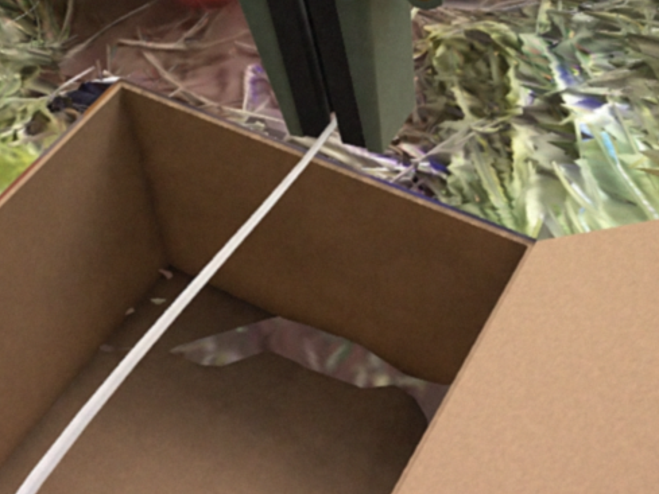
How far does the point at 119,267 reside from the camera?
0.77 meters

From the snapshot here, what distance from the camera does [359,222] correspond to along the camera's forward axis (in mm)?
646

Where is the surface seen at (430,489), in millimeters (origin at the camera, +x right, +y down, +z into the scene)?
(48, 117, 460)

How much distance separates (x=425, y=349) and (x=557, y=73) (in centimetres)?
32.8

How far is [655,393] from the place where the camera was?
1.352ft

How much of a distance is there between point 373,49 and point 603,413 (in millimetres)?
259

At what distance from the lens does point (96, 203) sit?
70.5 centimetres

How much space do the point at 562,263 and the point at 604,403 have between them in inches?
4.78

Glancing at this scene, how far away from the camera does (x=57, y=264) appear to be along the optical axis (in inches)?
27.15

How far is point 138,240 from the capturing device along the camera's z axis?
780mm

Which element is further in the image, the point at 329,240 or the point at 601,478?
the point at 329,240

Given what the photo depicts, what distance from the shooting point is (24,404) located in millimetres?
724

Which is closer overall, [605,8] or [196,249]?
[196,249]

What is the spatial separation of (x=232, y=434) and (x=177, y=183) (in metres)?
0.20

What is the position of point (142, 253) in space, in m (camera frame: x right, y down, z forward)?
(-0.161, 0.006, 0.795)

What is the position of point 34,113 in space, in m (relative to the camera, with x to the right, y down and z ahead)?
(-0.300, -0.136, 0.932)

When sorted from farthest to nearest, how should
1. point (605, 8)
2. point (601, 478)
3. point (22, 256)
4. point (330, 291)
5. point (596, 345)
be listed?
point (605, 8)
point (330, 291)
point (22, 256)
point (596, 345)
point (601, 478)

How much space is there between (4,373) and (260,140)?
260 mm

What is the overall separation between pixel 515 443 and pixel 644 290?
0.330ft

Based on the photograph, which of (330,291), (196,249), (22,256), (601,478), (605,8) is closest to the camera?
(601,478)

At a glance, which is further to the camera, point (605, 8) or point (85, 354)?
point (605, 8)

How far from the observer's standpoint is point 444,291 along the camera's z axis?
0.65 metres

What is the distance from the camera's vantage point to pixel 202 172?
70.4cm
